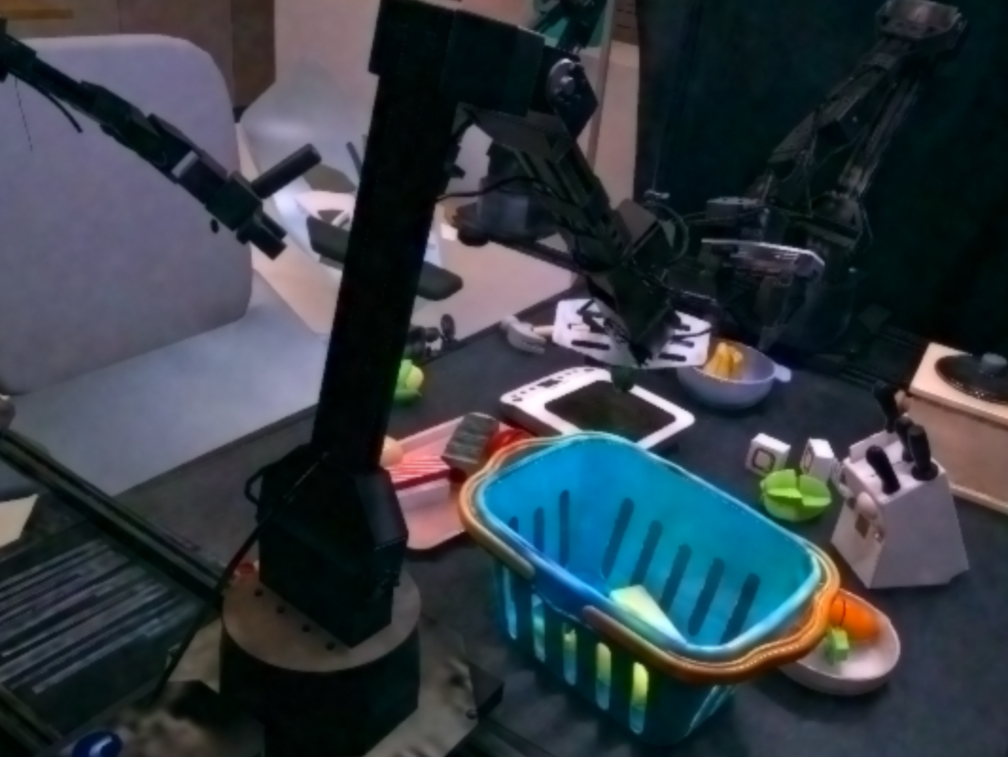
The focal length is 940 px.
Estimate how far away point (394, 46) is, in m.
0.482
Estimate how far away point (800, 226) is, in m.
1.303
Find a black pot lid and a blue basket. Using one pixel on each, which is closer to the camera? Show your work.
Black pot lid: pixel (1003, 388), depth ~ 103.3 cm
Blue basket: pixel (683, 701), depth ~ 63.9 cm
Depths: 63.9 < 103.3
Closer to the camera: blue basket
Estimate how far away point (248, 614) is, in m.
0.586
